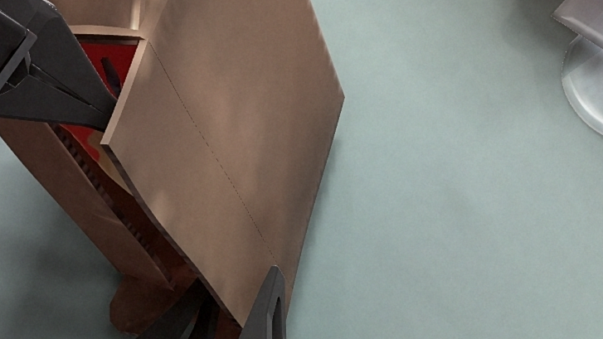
| the point at (352, 83) behind the point at (115, 193) (depth) (mm) | 94 |
| lens-to-point at (382, 238) distance (mm) | 580 |
| depth at the point at (441, 189) (mm) | 598 |
